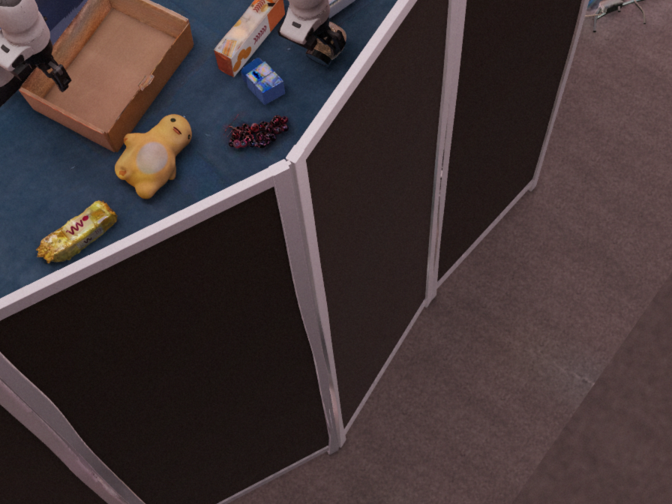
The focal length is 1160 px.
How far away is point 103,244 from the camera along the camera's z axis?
8.932 ft

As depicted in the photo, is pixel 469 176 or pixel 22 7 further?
pixel 469 176

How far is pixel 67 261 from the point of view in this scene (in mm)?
2709

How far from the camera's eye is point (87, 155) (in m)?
2.816

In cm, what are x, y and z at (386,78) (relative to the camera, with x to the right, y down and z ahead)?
(8.2, -28.2, 187.4)

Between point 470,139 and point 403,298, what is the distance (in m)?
0.546

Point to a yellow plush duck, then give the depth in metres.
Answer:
(160, 148), 2.708 metres

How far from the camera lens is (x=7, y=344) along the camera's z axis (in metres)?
1.697

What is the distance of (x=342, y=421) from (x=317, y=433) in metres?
0.084

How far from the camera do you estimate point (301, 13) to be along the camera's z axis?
2576 mm

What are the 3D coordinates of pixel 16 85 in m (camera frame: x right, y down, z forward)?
(-0.815, -0.424, 2.942)

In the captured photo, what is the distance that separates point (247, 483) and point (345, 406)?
0.348 metres

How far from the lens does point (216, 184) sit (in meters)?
2.772

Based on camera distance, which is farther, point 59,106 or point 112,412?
point 59,106

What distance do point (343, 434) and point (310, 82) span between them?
0.983m

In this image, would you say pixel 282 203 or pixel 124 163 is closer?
pixel 282 203

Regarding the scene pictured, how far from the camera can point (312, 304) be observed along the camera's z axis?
216.2 centimetres

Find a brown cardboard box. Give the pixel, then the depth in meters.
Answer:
[128, 27], 2.954 meters

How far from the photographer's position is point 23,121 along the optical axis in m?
2.862
